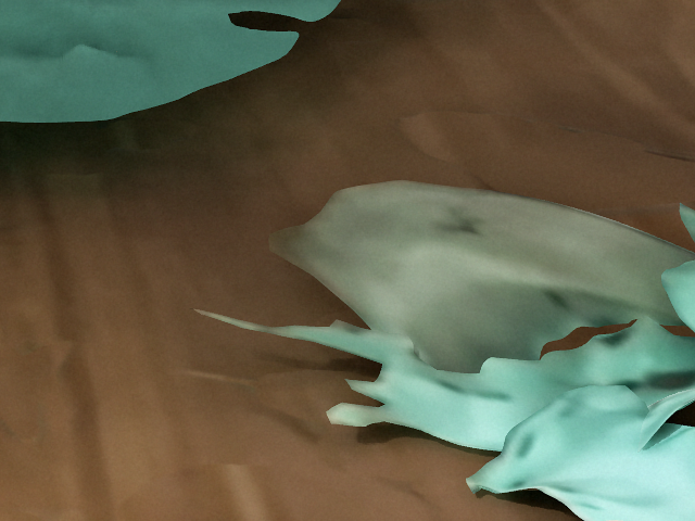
**How far are the pale scrap at pixel (471, 267) and the spot at pixel (67, 347) from each other? (in meters) Leave out the unit.**
0.075

**Depth estimate for the pale scrap at pixel (471, 267), please. (in meters) Leave out the unit.**
0.523

**Is the spot at pixel (421, 18) out past 1.3 metres from the camera?**
No.

**Along the viewing direction, how far away is the spot at pixel (100, 114)? (in meters) Leave out the unit.**
0.584

